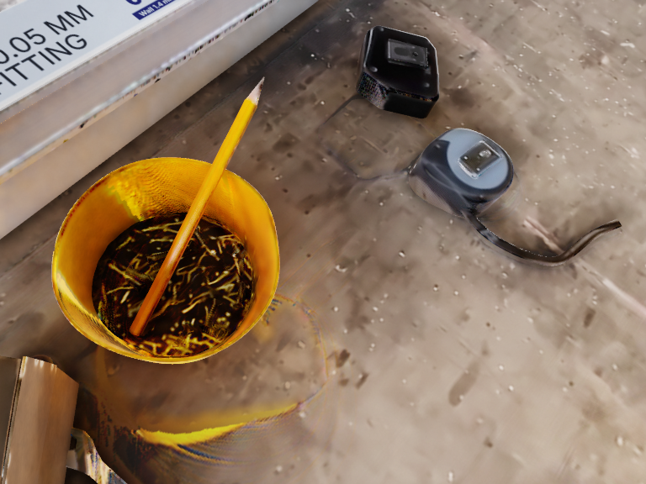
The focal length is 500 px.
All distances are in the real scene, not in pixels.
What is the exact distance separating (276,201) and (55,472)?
225 mm

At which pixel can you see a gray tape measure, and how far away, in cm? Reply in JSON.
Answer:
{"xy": [467, 161], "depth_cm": 40.0}

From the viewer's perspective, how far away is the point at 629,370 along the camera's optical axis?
397 mm

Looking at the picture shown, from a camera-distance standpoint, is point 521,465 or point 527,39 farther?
point 527,39

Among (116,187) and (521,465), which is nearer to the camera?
(116,187)

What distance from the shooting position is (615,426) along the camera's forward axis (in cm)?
37.5

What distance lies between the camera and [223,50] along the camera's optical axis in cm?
40.4

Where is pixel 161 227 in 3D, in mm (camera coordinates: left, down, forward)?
(106, -10, 330)

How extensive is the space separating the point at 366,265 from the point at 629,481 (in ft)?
0.80

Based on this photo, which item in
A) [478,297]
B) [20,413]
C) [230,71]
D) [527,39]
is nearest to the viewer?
[20,413]

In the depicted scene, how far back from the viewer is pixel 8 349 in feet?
1.02

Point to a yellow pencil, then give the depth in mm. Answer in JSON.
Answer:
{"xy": [221, 164], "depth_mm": 284}

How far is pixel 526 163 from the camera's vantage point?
1.512 feet

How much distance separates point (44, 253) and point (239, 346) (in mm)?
145

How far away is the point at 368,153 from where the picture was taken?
428 millimetres

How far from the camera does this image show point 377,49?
1.436ft

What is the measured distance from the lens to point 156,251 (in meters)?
0.32

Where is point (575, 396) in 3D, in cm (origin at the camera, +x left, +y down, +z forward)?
(-19.0, 11.6, 37.8)

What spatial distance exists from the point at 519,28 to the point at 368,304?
1.190 ft

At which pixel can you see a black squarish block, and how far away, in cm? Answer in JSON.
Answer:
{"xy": [411, 64], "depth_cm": 44.0}
